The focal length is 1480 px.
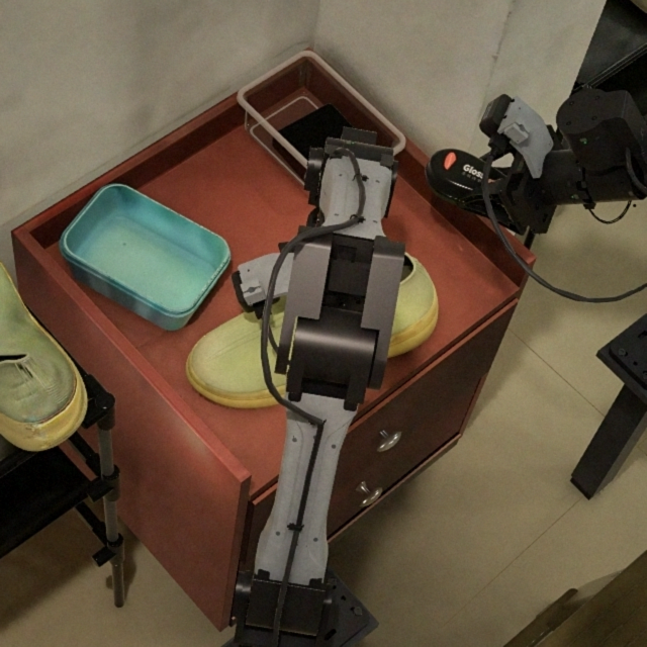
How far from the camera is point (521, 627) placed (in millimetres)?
1950

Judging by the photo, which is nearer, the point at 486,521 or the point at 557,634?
the point at 557,634

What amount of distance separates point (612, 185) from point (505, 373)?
0.70 metres

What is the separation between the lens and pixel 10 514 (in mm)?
1544

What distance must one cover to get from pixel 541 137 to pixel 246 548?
56.5cm

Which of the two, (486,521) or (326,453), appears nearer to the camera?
(326,453)

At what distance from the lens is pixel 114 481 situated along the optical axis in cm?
155.9

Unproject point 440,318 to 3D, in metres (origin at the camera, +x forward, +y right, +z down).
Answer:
(1.696, 0.134, -0.005)

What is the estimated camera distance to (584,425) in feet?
6.94

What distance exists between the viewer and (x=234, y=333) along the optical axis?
1.59m

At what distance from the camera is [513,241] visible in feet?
5.58

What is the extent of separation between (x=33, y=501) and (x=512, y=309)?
1.960 feet

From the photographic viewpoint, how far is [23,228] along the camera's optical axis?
163.9 centimetres

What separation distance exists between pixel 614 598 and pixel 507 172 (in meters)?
0.47

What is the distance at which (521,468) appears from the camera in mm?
2070

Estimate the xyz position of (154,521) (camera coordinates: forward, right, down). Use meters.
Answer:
(1.847, -0.211, 0.246)

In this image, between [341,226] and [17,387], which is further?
[17,387]
